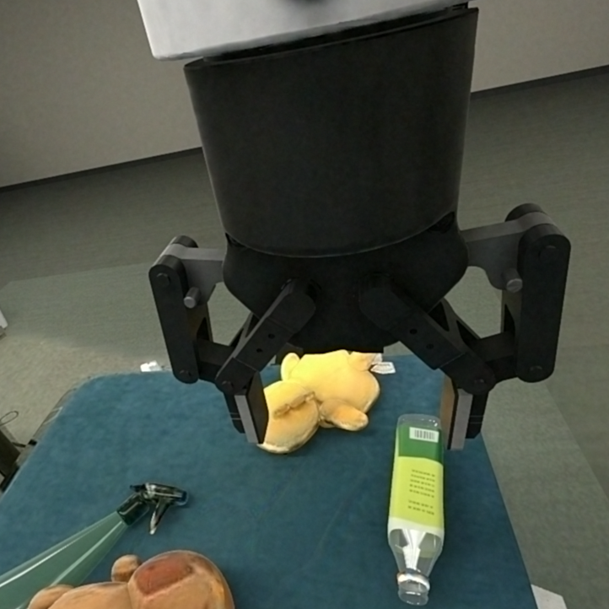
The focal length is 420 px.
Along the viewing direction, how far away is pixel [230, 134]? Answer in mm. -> I'd say 105 millimetres.
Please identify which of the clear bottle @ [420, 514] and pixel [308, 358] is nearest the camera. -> The clear bottle @ [420, 514] sits closer.
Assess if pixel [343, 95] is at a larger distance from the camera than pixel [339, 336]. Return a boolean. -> false
